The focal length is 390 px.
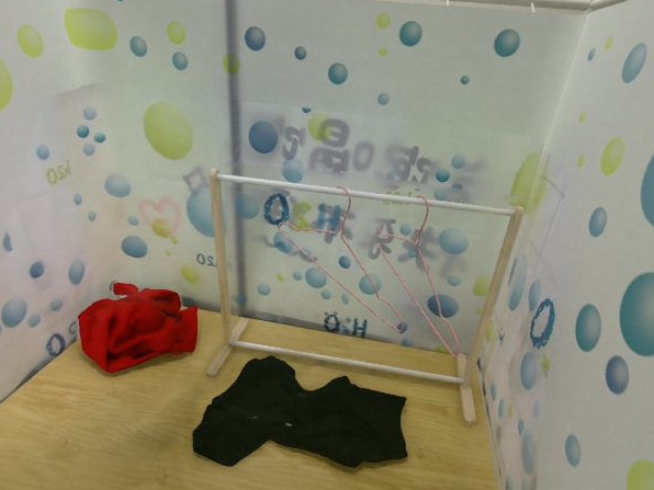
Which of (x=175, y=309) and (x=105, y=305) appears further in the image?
(x=175, y=309)

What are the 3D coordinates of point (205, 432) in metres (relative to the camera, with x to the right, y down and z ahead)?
(-0.234, 0.362, 0.756)

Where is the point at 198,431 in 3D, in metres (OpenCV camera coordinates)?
(-0.249, 0.361, 0.757)

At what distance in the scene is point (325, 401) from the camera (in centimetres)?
82.3

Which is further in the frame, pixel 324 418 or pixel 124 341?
pixel 124 341

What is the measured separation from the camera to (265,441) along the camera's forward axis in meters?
0.748

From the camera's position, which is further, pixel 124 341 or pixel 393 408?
pixel 124 341

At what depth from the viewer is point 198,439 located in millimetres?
742

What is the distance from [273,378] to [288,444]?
0.159 metres

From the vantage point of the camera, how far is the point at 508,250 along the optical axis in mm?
736

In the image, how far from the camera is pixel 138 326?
0.909 m

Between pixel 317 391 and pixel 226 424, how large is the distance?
19.5 cm

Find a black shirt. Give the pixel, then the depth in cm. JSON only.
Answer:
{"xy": [239, 428], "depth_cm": 76.0}

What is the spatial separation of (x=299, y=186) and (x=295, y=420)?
466 mm

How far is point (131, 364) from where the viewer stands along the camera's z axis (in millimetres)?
888

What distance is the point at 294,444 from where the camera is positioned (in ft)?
2.430

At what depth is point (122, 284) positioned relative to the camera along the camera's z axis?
1.029 metres

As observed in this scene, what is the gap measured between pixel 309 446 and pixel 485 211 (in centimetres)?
55.4

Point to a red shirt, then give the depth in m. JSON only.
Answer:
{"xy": [142, 333], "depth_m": 0.909}
